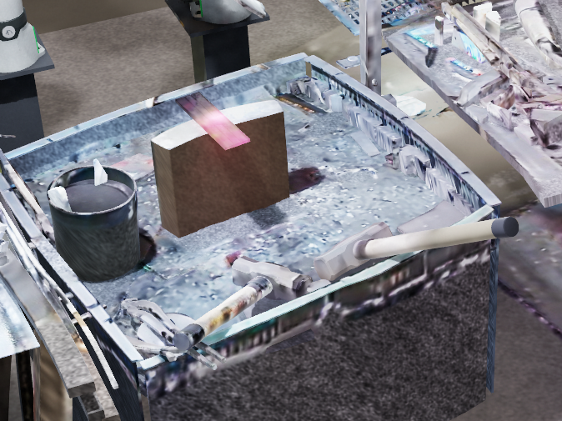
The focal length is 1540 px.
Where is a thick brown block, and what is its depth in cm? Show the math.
Position in the image: (190, 199)
Edge pixels: (156, 188), (285, 145)
Size in the image = √((285 − 156)² + (188 − 145)²) = 136 px
True size ≈ 32.5 cm
Distance from the camera = focal length × true size ÷ size in the image = 1540 × 32.5 ÷ 136 = 368.0 cm
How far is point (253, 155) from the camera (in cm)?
362.8
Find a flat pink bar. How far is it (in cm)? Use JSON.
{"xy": [223, 136], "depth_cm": 349.9}
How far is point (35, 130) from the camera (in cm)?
415.9
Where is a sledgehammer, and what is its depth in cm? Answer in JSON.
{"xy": [283, 283], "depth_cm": 335.0}
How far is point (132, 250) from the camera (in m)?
3.511
